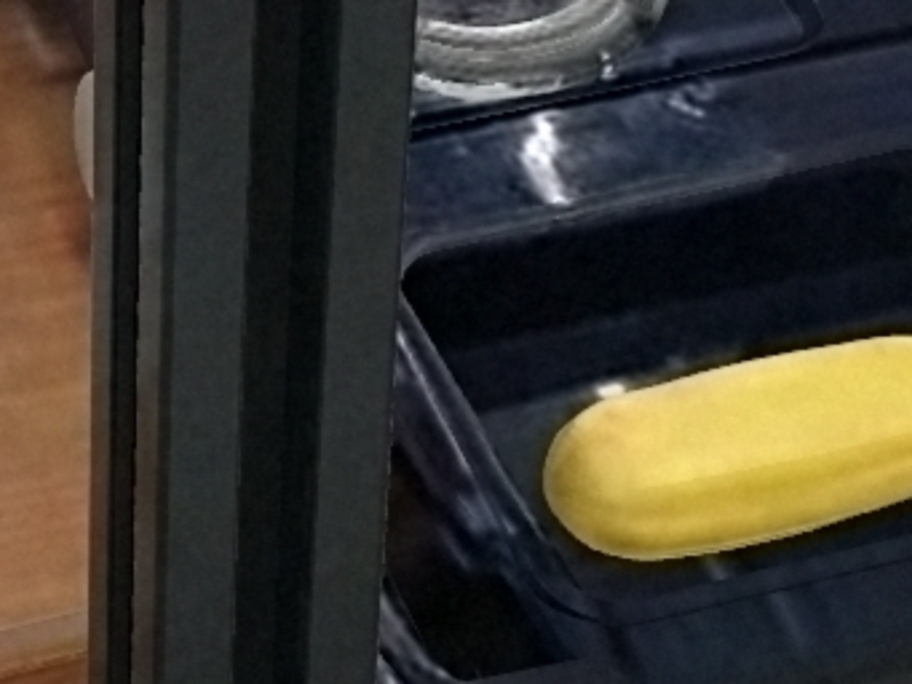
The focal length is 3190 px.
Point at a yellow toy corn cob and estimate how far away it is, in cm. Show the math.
Position in the image: (873, 410)
Edge pixels: (753, 361), (797, 534)
Span in the image = sqrt((797 - 753)**2 + (534 - 361)**2) = 179 px
Actual span ~ 3.1 cm
Distance = focal length * actual span / span in the image = 3190 * 3.1 / 179 = 55.2 cm
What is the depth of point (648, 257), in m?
0.609
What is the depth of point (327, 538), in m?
0.261
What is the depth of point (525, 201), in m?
0.584
